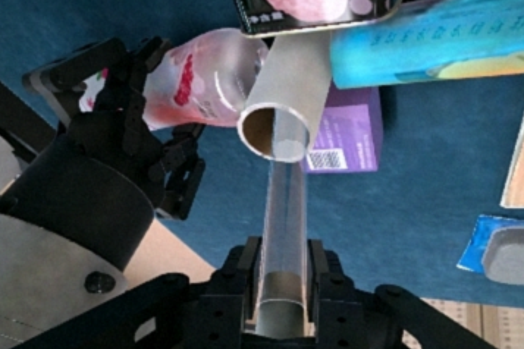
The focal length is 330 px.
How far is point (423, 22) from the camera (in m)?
0.183
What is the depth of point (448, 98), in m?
0.255
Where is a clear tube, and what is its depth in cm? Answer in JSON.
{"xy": [286, 197], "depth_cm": 15.4}
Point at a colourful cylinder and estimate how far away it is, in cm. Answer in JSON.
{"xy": [502, 25], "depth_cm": 17.0}
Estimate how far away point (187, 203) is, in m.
0.274
